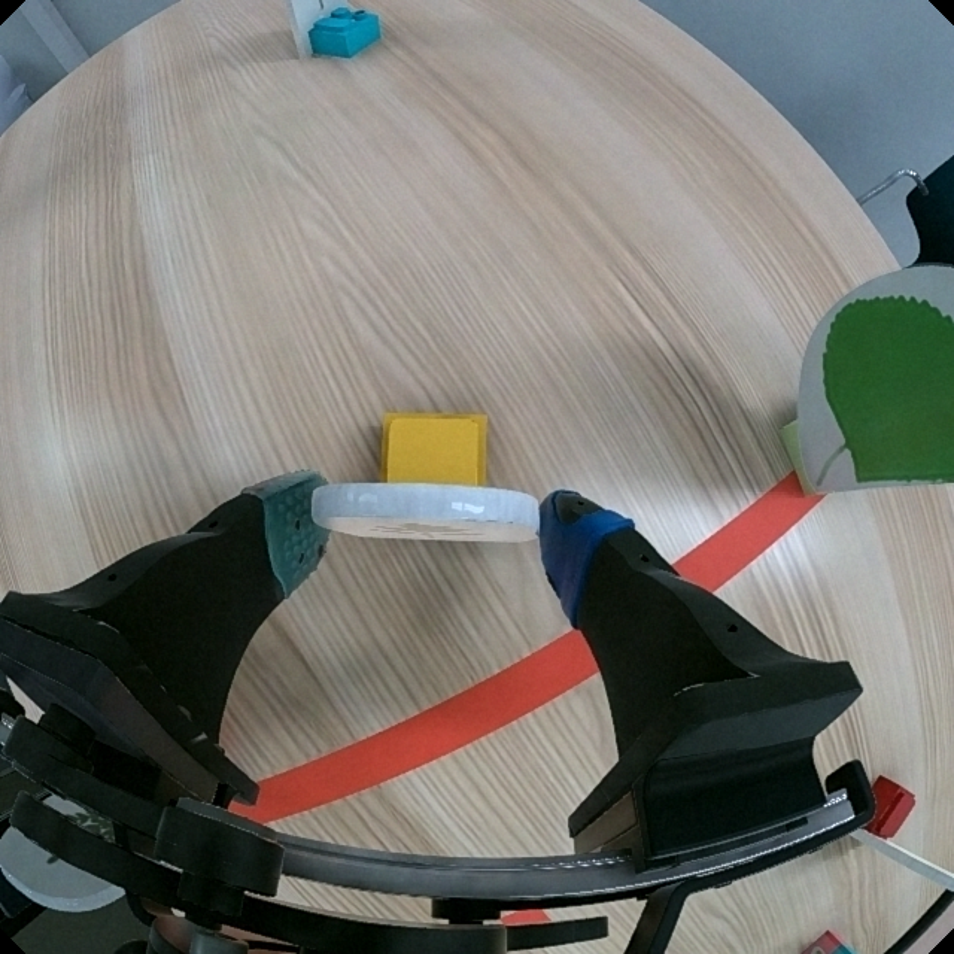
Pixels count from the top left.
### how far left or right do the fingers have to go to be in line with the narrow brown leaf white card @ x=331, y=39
left: 78 millimeters

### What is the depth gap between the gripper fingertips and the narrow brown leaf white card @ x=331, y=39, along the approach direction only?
182 millimeters

